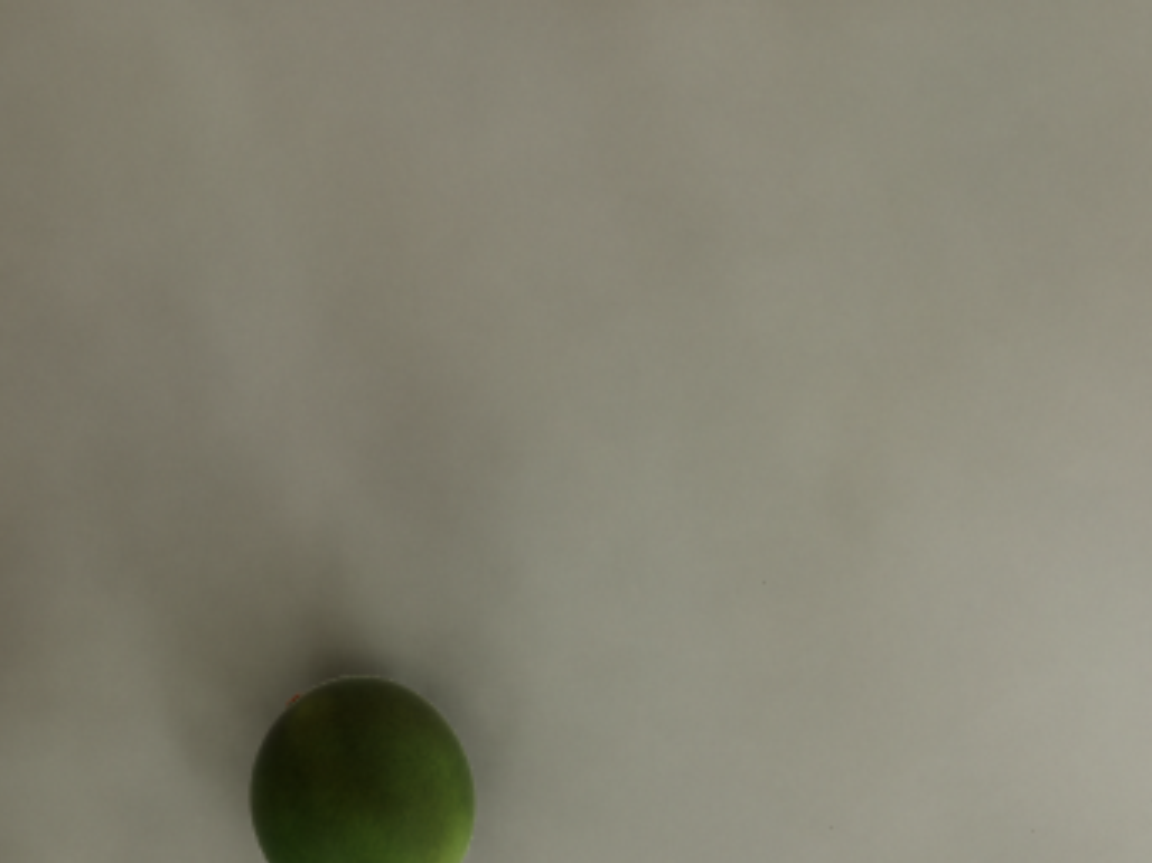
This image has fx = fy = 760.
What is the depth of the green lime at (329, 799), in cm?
18.7
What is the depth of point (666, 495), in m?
0.229
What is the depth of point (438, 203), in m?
0.230
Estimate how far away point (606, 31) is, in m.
0.229
